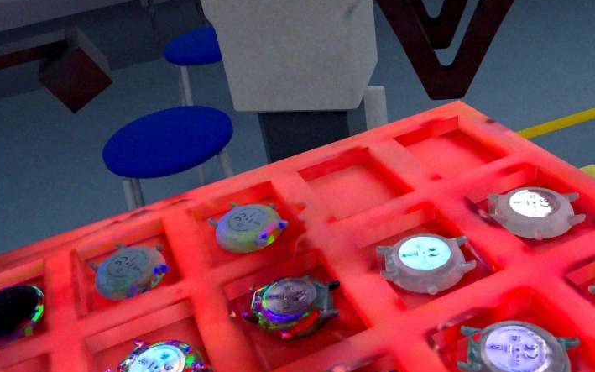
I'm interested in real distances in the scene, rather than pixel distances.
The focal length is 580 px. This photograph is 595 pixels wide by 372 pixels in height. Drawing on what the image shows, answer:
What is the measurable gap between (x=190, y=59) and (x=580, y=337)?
1.74m

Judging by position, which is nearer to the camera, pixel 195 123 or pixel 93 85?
pixel 93 85

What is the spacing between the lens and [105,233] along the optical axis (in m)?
0.38

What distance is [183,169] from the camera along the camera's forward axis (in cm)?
130.0

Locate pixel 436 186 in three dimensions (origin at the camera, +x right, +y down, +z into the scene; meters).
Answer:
(0.087, 0.001, 0.364)

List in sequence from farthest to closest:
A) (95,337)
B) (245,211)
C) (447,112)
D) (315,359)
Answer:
(447,112)
(245,211)
(95,337)
(315,359)

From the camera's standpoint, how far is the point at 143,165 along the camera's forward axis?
1.30m

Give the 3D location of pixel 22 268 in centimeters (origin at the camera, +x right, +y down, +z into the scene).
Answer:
(-17.2, 5.2, 36.6)

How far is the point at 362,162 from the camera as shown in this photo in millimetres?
423

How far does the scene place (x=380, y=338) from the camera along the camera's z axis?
27.1 centimetres

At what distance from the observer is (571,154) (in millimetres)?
1883

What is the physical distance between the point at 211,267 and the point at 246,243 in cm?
3.0

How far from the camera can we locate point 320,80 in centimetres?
69.2

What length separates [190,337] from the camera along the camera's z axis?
0.31 metres

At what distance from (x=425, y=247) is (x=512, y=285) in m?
0.05

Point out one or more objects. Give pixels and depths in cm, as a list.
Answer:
- round watch (230, 232): 36.0 cm
- stool (206, 135): 137.2 cm

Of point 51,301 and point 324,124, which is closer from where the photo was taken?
point 51,301

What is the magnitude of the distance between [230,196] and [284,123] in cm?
37.8
